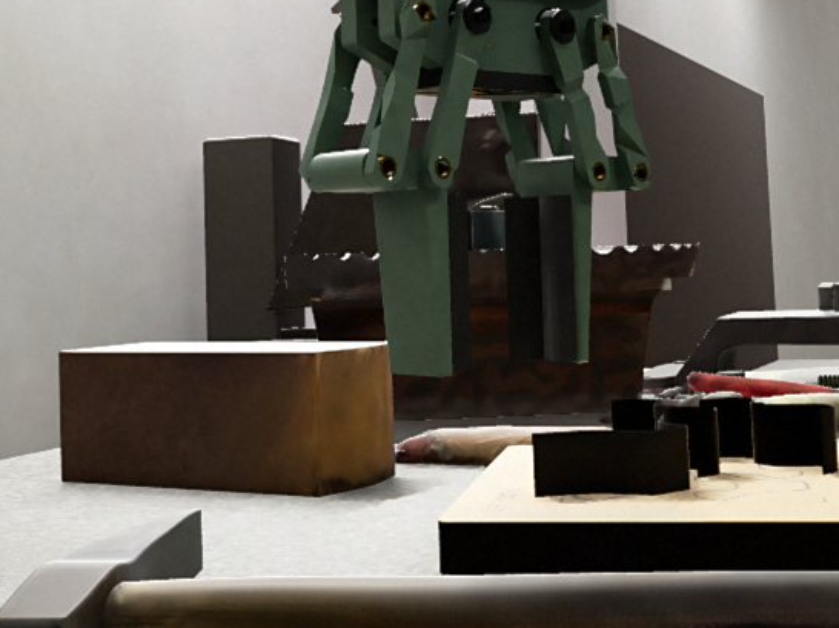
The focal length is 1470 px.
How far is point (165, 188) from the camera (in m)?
1.159
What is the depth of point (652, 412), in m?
0.624
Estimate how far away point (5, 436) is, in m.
0.967
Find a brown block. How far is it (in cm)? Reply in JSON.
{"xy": [249, 410], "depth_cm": 68.4}
